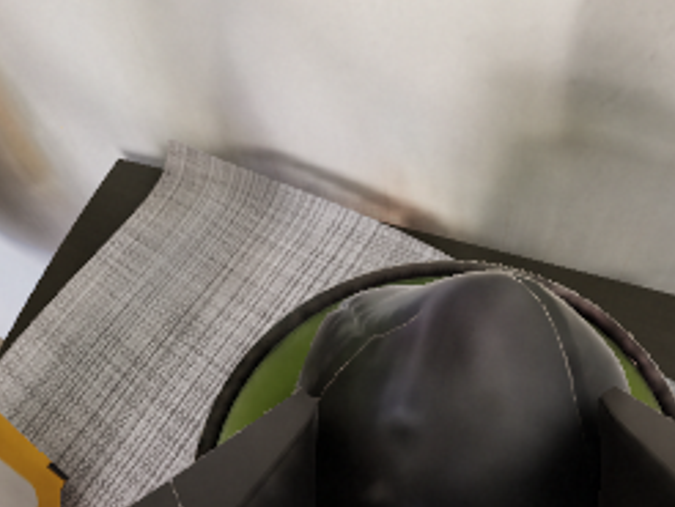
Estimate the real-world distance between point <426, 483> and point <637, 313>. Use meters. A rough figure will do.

0.18

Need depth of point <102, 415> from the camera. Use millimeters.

226

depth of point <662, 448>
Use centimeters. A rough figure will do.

7

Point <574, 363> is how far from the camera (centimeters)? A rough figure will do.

8

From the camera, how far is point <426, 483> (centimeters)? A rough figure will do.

7

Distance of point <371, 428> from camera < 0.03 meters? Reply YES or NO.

NO

